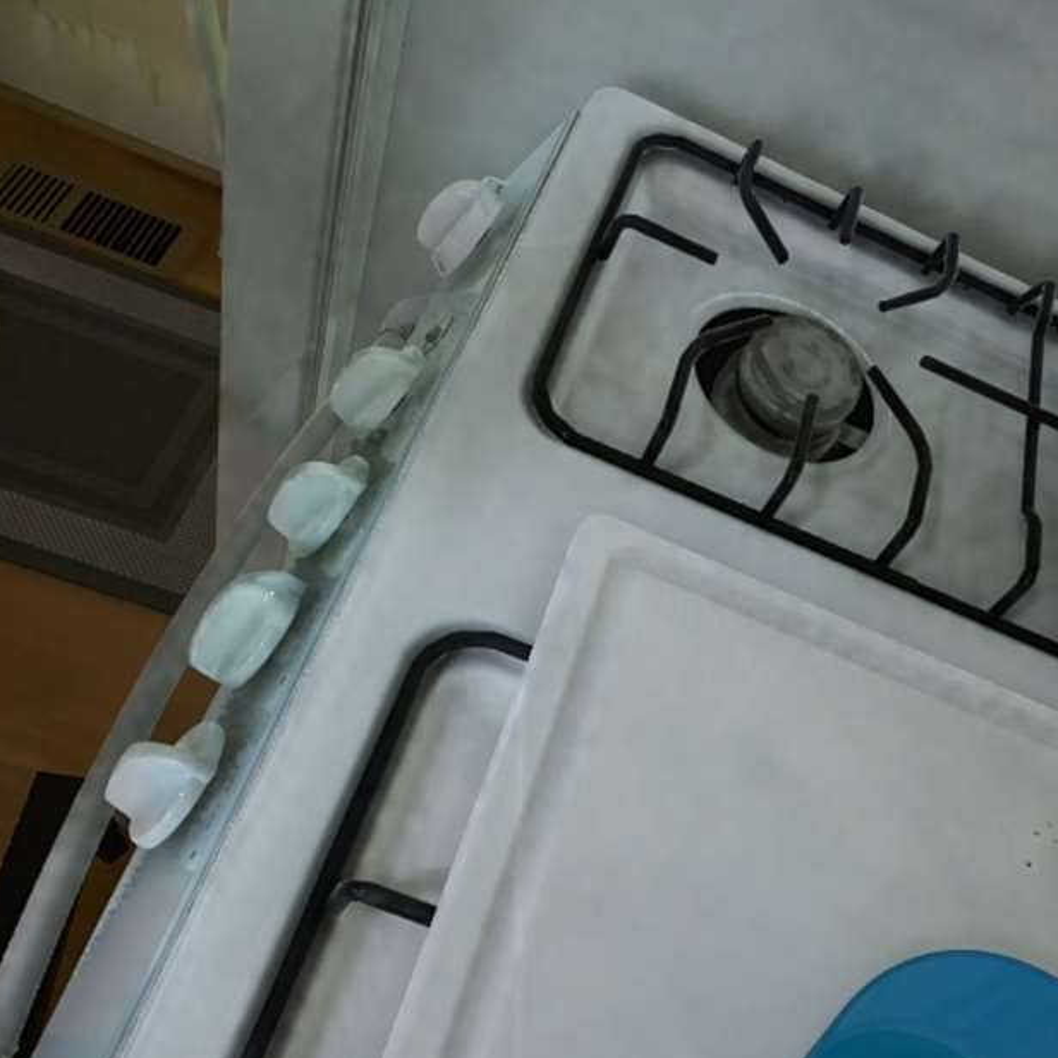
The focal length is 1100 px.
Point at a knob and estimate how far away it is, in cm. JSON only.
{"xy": [322, 498], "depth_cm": 46.4}
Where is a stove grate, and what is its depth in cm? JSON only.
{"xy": [595, 249], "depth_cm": 52.1}
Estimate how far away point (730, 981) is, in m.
0.328
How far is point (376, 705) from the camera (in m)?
0.380
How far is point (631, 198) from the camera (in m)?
0.568
